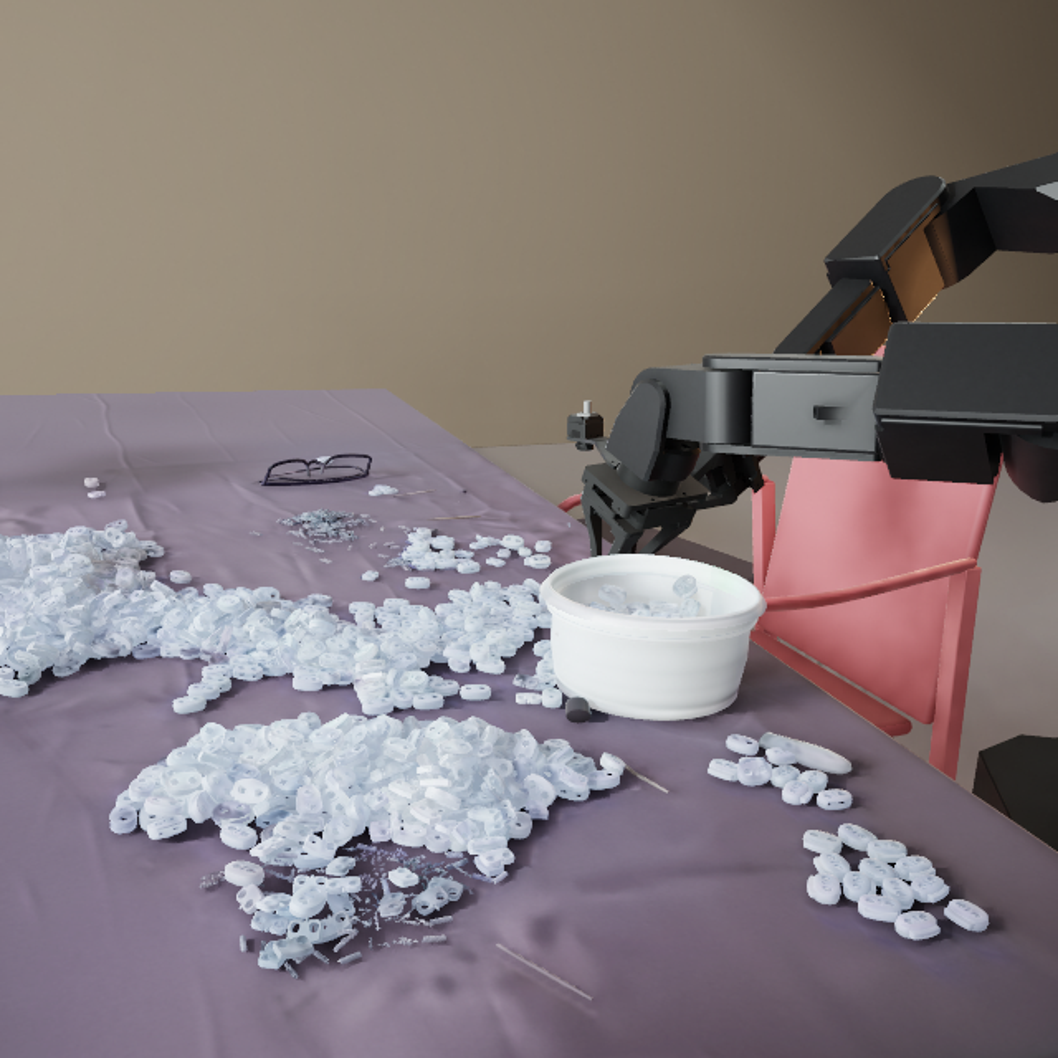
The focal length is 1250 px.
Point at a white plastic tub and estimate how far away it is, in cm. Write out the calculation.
Pixel: (667, 683)
Edges: (550, 628), (748, 646)
Size in pixels = √((748 - 550)² + (646 - 628)²) = 199 px
Real size ≈ 14.6 cm
Distance = focal length × real size / size in pixels = 1250 × 14.6 / 199 = 91.7 cm
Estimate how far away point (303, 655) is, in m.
0.954
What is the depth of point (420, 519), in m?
1.382
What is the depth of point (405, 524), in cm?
136.0
